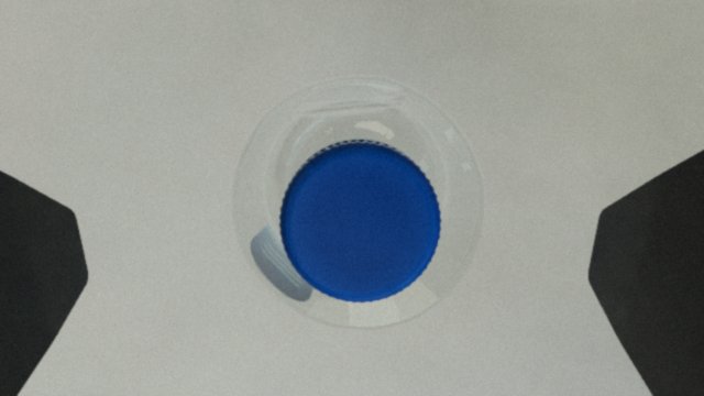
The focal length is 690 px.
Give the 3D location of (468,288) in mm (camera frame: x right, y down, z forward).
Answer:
(47, 37, 282)

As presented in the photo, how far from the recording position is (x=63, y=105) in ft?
0.90

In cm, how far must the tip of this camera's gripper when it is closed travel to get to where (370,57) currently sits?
18.7

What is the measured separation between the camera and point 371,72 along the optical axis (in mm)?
274

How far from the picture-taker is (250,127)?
0.904ft

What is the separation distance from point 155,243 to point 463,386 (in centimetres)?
13.9

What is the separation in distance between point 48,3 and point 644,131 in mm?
242

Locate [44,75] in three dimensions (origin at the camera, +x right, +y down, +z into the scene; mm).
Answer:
(-122, -49, 273)

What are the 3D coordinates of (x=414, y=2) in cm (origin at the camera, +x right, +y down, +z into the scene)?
(2.5, -7.7, 27.2)

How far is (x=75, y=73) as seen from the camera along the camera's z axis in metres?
0.27

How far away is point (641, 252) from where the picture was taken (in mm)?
81

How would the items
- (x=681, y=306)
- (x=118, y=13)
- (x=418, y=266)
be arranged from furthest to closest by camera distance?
(x=118, y=13) > (x=418, y=266) > (x=681, y=306)

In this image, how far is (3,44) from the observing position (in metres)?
0.27

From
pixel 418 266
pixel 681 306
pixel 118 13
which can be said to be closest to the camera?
pixel 681 306

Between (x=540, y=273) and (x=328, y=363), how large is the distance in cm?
9.5

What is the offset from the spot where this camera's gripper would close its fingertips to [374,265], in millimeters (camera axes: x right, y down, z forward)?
(6, 7, 34)

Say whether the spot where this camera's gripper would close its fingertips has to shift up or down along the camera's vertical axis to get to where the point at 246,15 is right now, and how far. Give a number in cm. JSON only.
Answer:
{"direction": "up", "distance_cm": 7.8}

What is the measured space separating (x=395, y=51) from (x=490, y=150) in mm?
55

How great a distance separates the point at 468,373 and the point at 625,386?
66 millimetres

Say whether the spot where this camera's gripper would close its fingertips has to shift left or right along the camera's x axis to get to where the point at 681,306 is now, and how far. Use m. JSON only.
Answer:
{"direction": "right", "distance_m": 0.037}

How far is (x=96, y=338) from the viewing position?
0.28 m

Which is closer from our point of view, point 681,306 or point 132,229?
point 681,306

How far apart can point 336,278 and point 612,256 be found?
5.6 cm

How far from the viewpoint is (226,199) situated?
278mm

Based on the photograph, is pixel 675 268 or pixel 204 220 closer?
pixel 675 268

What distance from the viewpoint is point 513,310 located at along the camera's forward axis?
283 millimetres

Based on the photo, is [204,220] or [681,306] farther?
[204,220]
